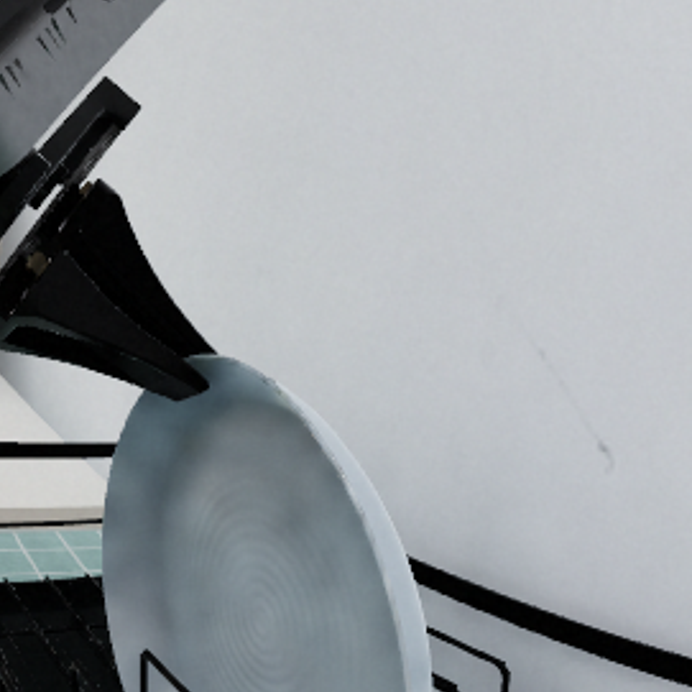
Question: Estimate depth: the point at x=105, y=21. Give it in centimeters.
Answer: approx. 16 centimeters

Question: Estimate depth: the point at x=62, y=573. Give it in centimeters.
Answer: approx. 55 centimeters

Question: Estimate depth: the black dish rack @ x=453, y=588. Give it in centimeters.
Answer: approx. 32 centimeters

